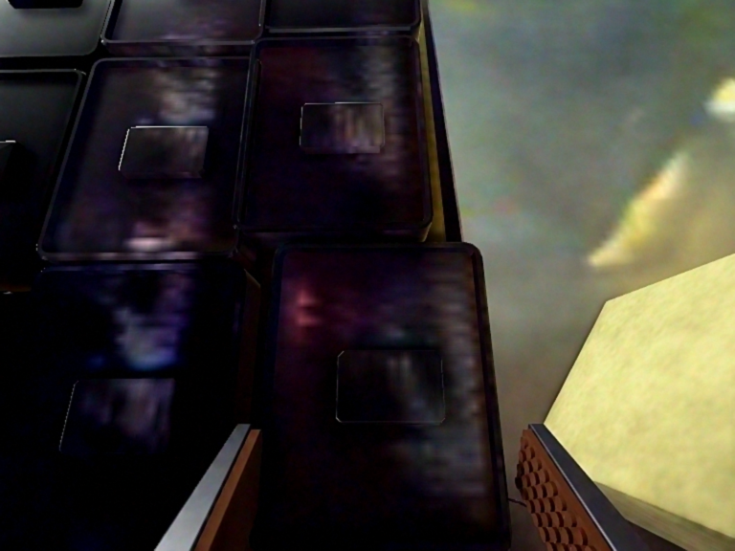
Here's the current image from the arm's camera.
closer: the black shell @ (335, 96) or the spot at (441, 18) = the black shell @ (335, 96)
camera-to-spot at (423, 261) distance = 0.125m
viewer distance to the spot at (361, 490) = 0.103m
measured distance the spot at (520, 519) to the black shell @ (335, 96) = 0.909m
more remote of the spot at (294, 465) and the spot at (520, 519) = the spot at (520, 519)
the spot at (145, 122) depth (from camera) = 0.144m
